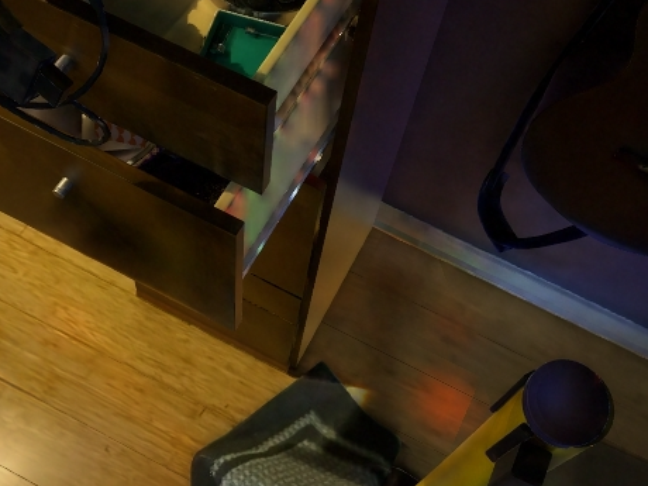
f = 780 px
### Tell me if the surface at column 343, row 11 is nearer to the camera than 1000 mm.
yes

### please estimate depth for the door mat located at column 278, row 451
1464 mm

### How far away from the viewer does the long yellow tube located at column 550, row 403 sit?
537 mm

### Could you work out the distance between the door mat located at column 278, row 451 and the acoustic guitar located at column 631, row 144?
850 mm

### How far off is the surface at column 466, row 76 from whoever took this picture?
1298 mm

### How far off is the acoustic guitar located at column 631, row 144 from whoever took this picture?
999 mm

